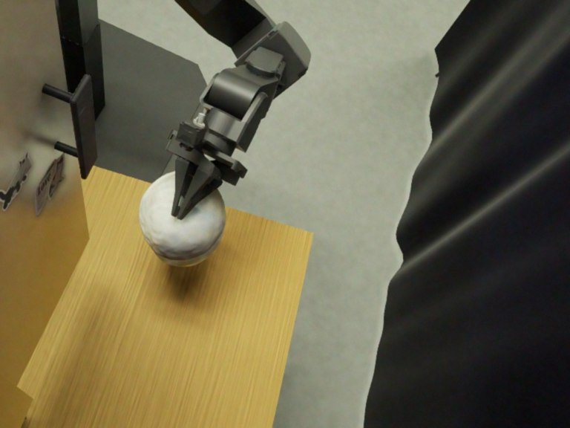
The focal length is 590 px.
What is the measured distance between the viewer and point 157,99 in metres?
1.717

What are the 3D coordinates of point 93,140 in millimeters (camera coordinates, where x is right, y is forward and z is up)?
(-176, 542, 68)

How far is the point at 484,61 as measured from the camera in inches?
74.66

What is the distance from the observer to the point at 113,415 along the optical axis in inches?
35.74

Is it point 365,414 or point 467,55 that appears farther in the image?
point 467,55

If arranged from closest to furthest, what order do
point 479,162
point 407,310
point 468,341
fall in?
1. point 468,341
2. point 479,162
3. point 407,310

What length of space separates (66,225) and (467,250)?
40.14 inches

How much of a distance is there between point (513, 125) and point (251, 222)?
2.455 feet

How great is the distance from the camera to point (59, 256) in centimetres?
72.9

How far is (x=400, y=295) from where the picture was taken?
178.5 cm

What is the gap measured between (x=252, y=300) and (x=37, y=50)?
2.189 feet

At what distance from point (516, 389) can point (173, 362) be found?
0.587 m

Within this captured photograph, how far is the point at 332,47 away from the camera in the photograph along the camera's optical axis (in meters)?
2.266

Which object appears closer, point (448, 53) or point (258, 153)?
point (258, 153)

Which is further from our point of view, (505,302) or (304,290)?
(304,290)

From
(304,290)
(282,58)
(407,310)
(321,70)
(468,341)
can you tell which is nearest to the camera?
(282,58)

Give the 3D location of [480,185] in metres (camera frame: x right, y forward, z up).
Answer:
(0.508, 1.535, 0.074)

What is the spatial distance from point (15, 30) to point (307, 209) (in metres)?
1.611

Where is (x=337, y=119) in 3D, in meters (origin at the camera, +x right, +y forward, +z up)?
(0.190, 2.144, 0.344)

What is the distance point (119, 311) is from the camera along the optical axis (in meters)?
0.969

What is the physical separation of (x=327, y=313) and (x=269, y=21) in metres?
1.056

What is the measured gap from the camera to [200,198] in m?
0.797

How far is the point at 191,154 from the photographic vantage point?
0.762 meters
